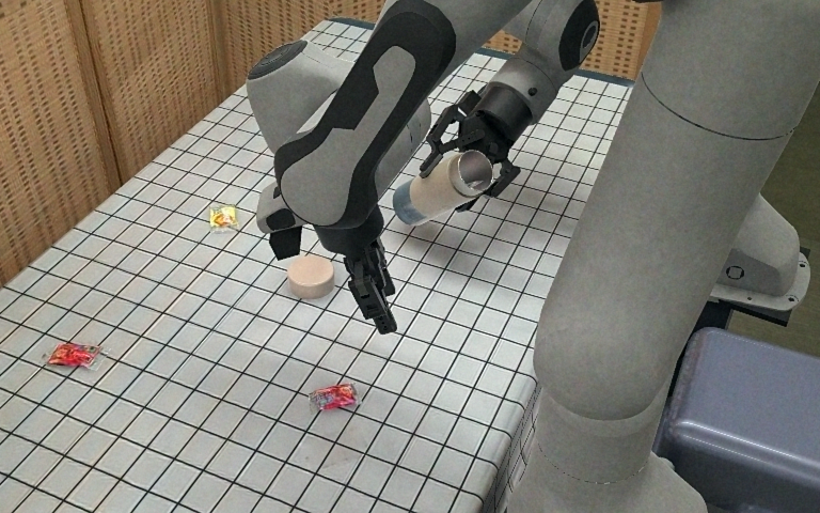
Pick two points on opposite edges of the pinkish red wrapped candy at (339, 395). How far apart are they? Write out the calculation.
Physical span ≈ 6.1 cm
Edges: (308, 402), (358, 392)
Span in the image = sqrt((358 - 308)^2 + (402 - 392)^2) = 51 px
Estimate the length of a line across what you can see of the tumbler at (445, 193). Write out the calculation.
Physical span ≈ 5.9 cm
Edges: (433, 168), (453, 208)
Span in the image = sqrt((453 - 433)^2 + (208 - 168)^2) = 45 px
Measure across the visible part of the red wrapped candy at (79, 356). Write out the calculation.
Physical span ≈ 7.7 cm
Edges: (45, 352), (104, 359)
Span in the image = sqrt((104 - 45)^2 + (359 - 352)^2) = 59 px
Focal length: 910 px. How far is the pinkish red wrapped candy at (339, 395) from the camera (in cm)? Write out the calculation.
Distance from the camera = focal length * physical span / span in the image = 910 * 6.1 / 51 = 108.8 cm
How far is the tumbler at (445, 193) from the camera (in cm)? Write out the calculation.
Distance from the camera = focal length * physical span / span in the image = 910 * 5.9 / 45 = 119.3 cm
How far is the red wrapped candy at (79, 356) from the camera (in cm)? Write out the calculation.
Distance from the camera = focal length * physical span / span in the image = 910 * 7.7 / 59 = 118.8 cm
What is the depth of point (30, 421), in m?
1.061
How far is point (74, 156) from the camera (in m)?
1.686
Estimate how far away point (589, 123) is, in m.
1.577
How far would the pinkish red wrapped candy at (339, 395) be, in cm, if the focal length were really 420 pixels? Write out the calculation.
Distance from the camera = focal length * physical span / span in the image = 420 * 6.1 / 51 = 50.2 cm
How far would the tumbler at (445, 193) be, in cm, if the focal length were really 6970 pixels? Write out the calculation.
Distance from the camera = focal length * physical span / span in the image = 6970 * 5.9 / 45 = 913.8 cm
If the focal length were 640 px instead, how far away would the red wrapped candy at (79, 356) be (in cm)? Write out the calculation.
Distance from the camera = focal length * physical span / span in the image = 640 * 7.7 / 59 = 83.5 cm
